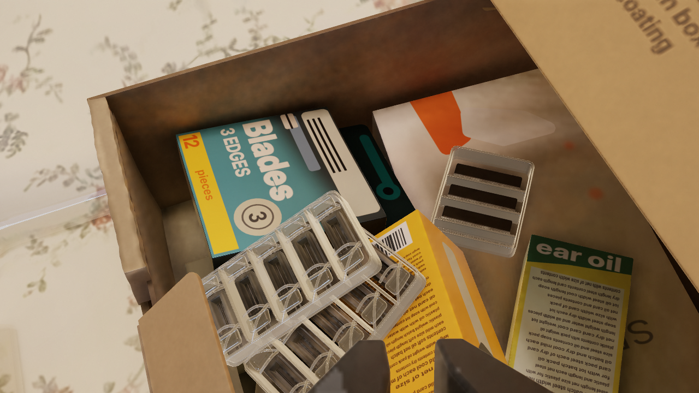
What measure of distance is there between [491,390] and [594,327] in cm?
23.9

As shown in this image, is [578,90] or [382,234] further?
[382,234]

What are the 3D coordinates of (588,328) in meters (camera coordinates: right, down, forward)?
(0.101, 0.056, 0.303)

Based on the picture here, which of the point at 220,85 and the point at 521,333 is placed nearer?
the point at 521,333

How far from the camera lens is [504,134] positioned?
384mm

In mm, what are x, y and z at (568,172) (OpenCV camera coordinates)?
(113, -13, 371)

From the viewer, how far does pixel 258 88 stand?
13.98 inches

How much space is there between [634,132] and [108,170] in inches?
8.58

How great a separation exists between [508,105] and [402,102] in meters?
0.059

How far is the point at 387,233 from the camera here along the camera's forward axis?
0.319 m

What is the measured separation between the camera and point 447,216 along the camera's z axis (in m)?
0.353

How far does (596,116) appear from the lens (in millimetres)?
179

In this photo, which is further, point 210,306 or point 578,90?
point 210,306

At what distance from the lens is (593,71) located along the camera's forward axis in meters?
0.183

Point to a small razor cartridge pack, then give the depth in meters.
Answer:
(472,199), 0.357 meters

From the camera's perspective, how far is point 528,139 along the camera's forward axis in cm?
38.2

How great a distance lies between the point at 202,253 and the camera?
0.400m

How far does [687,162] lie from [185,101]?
243 mm
